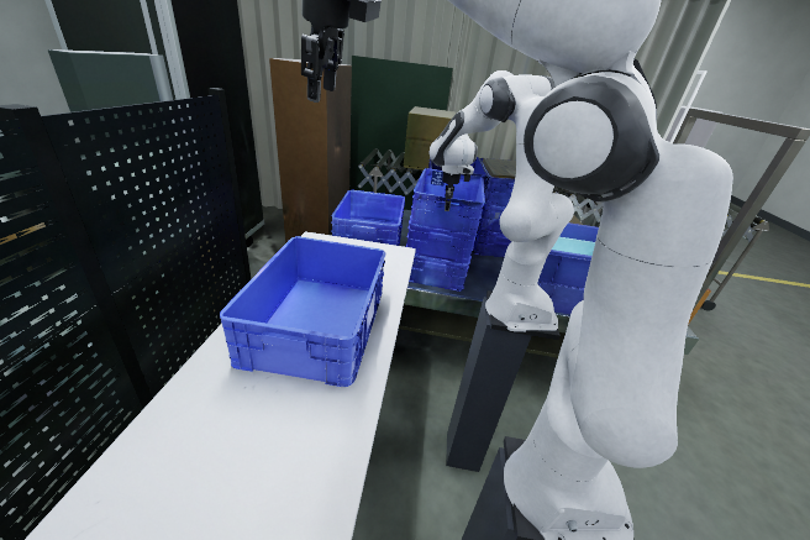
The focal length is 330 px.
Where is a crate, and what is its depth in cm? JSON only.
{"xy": [290, 333], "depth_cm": 73.6}
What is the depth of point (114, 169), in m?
0.840
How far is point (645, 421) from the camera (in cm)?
34.8
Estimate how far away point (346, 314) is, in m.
1.027
